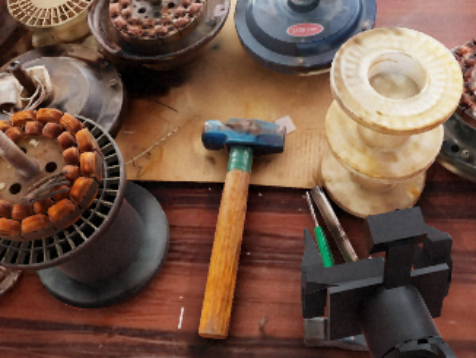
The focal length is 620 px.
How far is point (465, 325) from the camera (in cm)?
65.2
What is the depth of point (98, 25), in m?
0.800
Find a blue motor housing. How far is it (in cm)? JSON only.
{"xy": [348, 0], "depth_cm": 78.9}
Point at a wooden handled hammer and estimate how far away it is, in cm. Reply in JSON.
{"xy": [219, 288], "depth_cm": 66.8}
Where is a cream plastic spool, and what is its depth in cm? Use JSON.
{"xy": [392, 130], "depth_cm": 54.9}
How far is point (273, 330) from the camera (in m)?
0.666
